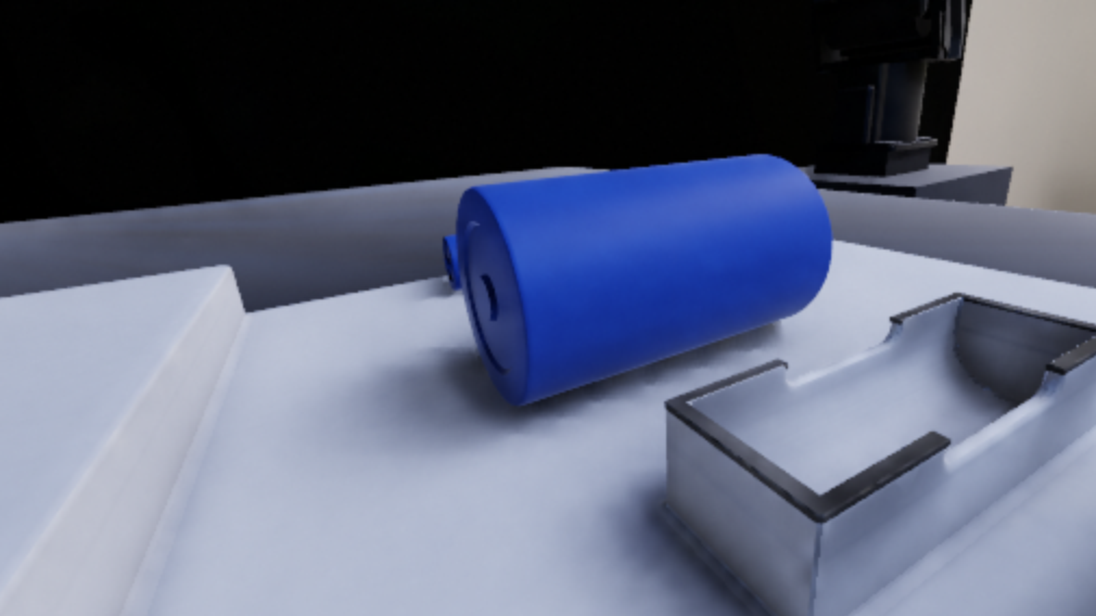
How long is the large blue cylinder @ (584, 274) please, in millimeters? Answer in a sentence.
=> I'd say 63 mm.
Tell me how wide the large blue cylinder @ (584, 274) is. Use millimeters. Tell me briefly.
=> Just about 30 mm.
